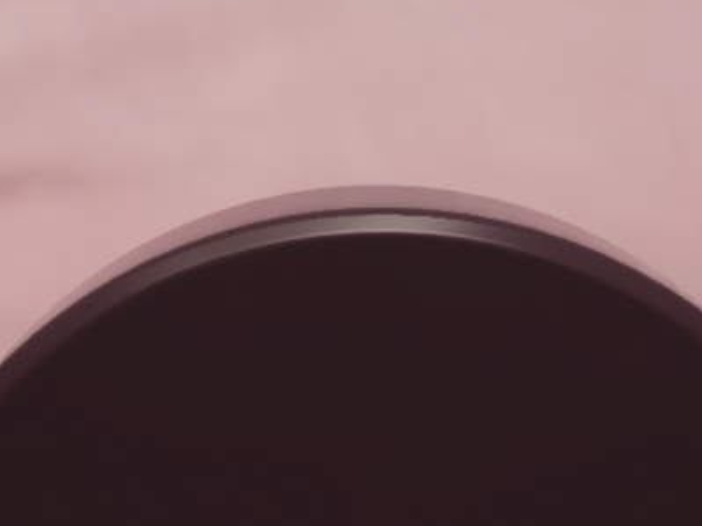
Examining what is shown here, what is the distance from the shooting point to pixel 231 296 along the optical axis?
8.0cm

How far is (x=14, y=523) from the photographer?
0.081 meters

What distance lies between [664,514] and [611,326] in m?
0.014

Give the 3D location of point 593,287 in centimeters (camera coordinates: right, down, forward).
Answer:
(1.7, 0.2, 8.0)

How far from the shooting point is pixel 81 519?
3.18 inches

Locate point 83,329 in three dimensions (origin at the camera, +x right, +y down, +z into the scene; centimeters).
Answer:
(-1.9, 0.5, 8.0)

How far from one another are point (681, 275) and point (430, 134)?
5.9cm

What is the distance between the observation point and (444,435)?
0.264 feet

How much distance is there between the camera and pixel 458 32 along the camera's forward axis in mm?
225

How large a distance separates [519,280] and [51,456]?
36 mm

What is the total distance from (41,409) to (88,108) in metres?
0.154

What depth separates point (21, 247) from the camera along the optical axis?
22.8cm

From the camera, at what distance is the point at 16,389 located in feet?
0.262

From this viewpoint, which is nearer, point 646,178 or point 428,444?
point 428,444

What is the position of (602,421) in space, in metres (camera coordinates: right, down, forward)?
(0.018, 0.011, 0.080)

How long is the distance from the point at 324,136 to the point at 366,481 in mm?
152

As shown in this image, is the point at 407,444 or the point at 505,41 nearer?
the point at 407,444

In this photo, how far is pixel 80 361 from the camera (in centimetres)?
8.0

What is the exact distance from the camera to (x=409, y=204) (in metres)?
0.082

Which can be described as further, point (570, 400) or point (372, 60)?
point (372, 60)
